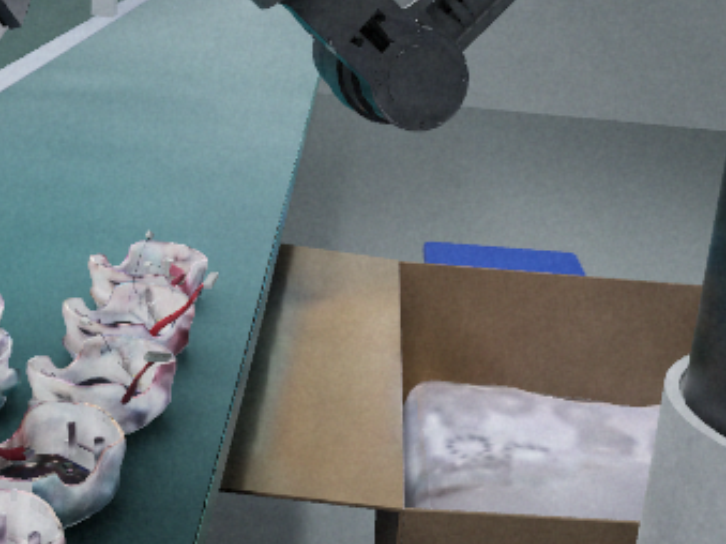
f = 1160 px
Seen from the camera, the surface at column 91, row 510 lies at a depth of sixty-three centimetres.
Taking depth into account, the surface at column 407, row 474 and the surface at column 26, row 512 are fifty-one centimetres apart.
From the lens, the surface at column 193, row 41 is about two hundred eleven centimetres away.
